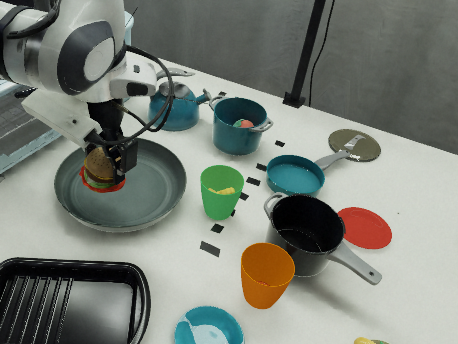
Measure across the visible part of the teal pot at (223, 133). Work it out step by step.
Real span: about 12.4 cm
Edge pixels: (213, 125), (272, 125)
Apparent span = 272 - 213 = 59 px
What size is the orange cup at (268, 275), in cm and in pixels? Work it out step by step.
Real span: about 9.6 cm
Edge pixels: (268, 243), (268, 309)
Apparent span = 309 - 243 = 66 px
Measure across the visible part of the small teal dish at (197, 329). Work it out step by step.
Real span: about 9.9 cm
Edge pixels: (174, 338), (244, 338)
Apparent span = 244 - 174 = 70 px
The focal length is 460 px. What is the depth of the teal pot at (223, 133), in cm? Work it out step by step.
Depth = focal length * real span / apparent span = 460 * 12.4 / 59 = 96.7 cm
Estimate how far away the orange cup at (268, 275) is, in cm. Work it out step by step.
Depth = focal length * real span / apparent span = 460 * 9.6 / 66 = 66.9 cm
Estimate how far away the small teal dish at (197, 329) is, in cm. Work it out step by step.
Depth = focal length * real span / apparent span = 460 * 9.9 / 70 = 65.1 cm
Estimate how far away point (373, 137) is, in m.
1.060
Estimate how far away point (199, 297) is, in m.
0.719
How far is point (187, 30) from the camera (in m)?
1.766
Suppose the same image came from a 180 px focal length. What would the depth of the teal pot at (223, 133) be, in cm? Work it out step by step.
Depth = focal length * real span / apparent span = 180 * 12.4 / 59 = 37.8 cm
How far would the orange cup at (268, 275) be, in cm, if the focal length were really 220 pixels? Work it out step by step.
Depth = focal length * real span / apparent span = 220 * 9.6 / 66 = 32.0 cm
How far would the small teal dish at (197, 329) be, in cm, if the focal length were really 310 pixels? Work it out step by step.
Depth = focal length * real span / apparent span = 310 * 9.9 / 70 = 43.8 cm
